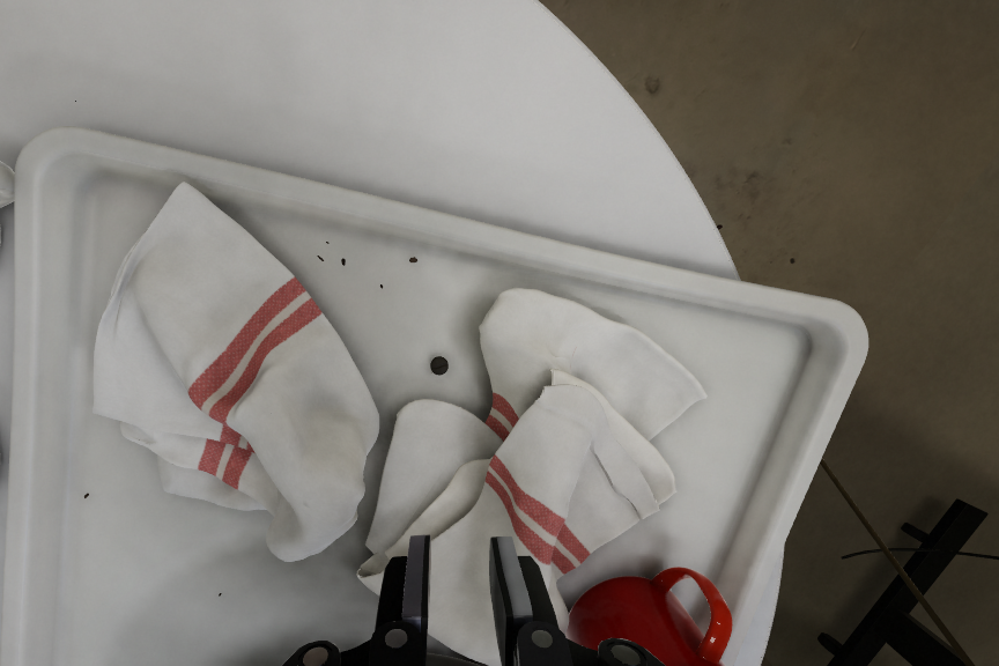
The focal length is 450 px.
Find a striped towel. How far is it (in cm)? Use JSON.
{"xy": [274, 406], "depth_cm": 20.5}
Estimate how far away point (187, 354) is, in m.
0.212
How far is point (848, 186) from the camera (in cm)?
97.3
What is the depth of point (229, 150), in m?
0.246
